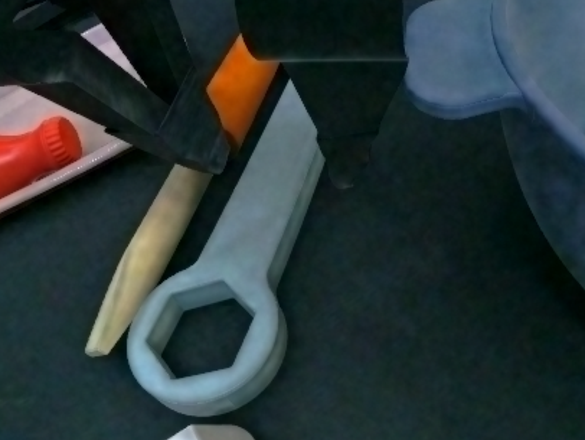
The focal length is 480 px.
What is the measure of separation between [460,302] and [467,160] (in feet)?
0.150

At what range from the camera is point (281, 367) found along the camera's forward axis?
10.8 centimetres

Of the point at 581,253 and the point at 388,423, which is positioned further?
the point at 388,423

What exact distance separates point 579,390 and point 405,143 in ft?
0.288

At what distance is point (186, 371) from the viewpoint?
0.370 ft

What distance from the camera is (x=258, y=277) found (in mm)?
113

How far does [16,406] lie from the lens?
11.4cm

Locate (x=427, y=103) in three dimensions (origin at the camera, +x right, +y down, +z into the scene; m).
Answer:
(0.022, -0.018, 0.075)

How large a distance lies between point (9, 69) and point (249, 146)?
9.9cm

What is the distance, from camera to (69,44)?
0.270ft

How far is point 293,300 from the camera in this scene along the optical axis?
0.392 ft

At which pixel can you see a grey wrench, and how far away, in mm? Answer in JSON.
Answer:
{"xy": [273, 181], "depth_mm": 133}

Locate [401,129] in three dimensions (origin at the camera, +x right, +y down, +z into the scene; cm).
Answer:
(3.5, -2.8, 14.9)

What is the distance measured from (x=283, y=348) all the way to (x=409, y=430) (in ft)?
0.111

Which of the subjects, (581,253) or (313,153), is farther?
(313,153)

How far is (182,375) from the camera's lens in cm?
11.2

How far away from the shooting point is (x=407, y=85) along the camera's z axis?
0.256 feet

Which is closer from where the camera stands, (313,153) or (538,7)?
(538,7)
